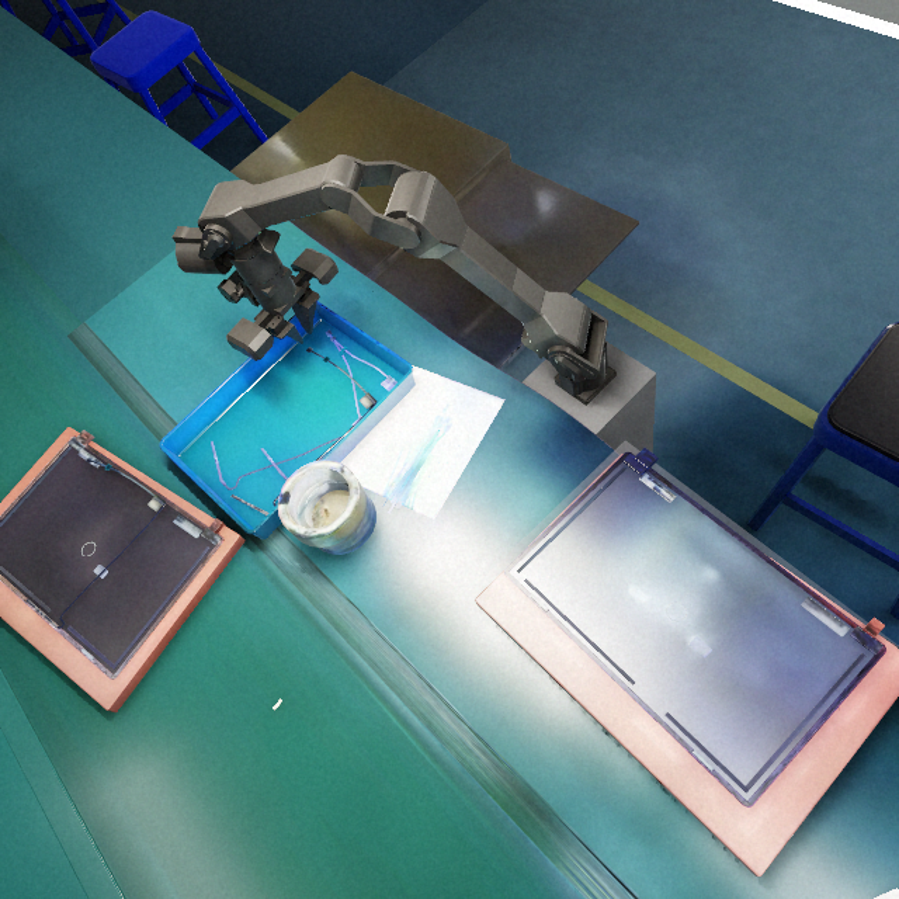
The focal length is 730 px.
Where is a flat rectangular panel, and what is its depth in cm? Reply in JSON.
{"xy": [652, 632], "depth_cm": 84.7}
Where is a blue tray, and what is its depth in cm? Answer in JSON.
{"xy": [240, 423], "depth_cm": 114.6}
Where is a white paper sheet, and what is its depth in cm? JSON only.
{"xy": [427, 454], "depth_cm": 104.8}
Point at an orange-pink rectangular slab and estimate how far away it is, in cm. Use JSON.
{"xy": [103, 693], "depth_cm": 96.4}
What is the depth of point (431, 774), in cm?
84.9
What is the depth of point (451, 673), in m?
0.896
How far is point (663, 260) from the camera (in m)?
2.052
